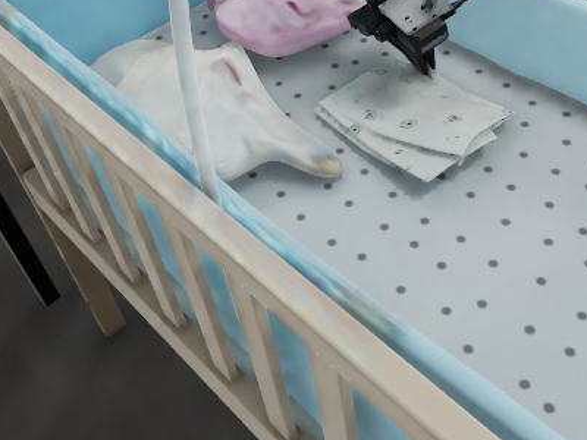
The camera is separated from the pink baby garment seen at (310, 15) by 925 millimeters.
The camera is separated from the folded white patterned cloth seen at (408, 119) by 801 millimeters.
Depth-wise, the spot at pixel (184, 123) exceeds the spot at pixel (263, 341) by 229 millimeters.
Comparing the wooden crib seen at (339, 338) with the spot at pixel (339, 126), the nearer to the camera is the wooden crib seen at (339, 338).
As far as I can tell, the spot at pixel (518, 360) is 623 millimeters from the camera.
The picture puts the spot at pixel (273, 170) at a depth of 805 millimeters.
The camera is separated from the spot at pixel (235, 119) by 786 millimeters.
